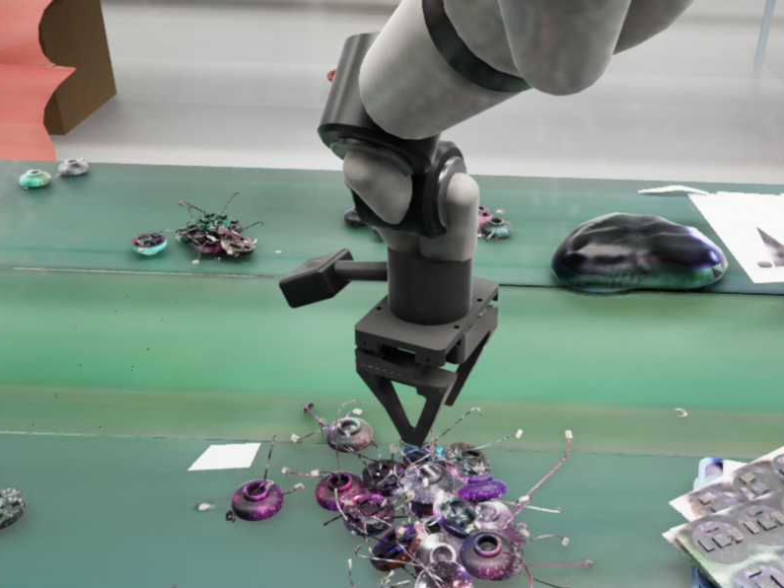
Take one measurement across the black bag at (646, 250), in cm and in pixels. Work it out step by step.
Actual size ≈ 20.9 cm
Opposite edges: (552, 254), (718, 247)
Size in pixels = √((718 - 552)² + (254 - 247)²) = 166 px
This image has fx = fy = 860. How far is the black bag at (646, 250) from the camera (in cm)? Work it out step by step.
Distance = focal length × actual size / size in pixels = 860 × 20.9 / 166 = 108.3 cm
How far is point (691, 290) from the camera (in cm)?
105.1
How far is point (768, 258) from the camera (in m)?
1.13
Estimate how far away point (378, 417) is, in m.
0.82
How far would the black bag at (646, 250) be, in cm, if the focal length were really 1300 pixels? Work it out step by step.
Distance = focal length × actual size / size in pixels = 1300 × 20.9 / 166 = 163.7 cm
